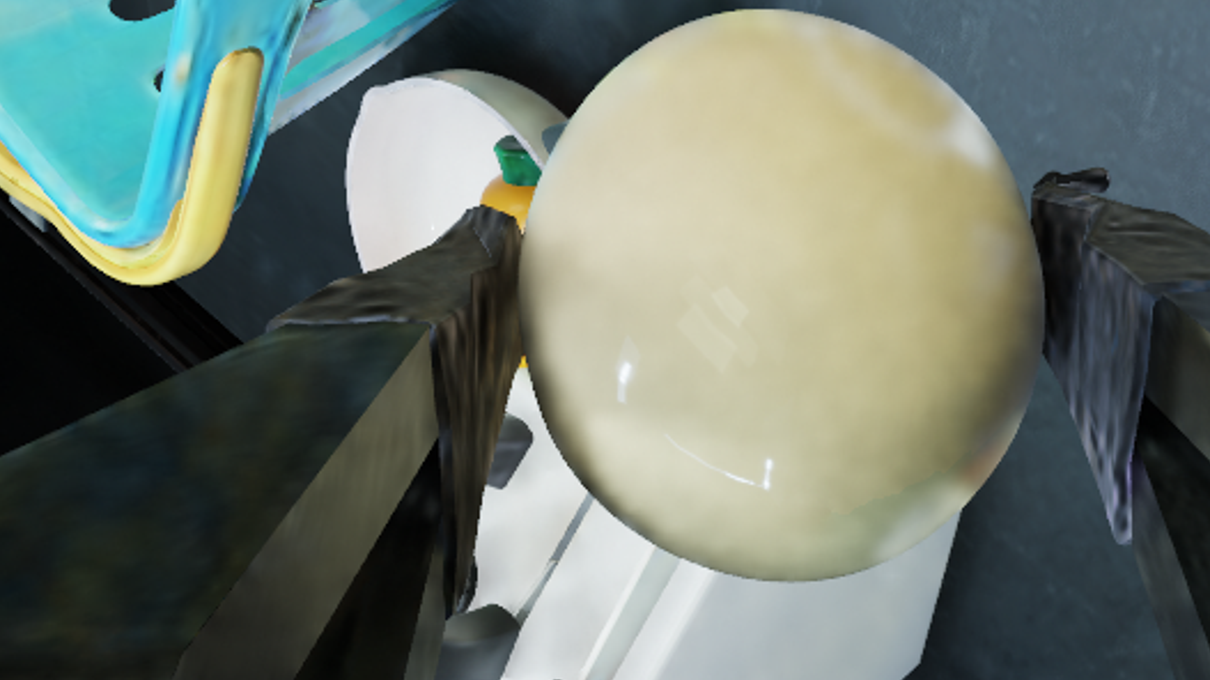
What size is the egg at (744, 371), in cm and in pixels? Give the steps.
Physical span ≈ 4.2 cm
Edges: (657, 546), (904, 51)
Apparent span = √((904 − 657)² + (546 − 51)²) = 553 px
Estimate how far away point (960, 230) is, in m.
0.12
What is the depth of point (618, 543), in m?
0.37
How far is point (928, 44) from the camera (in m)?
0.41
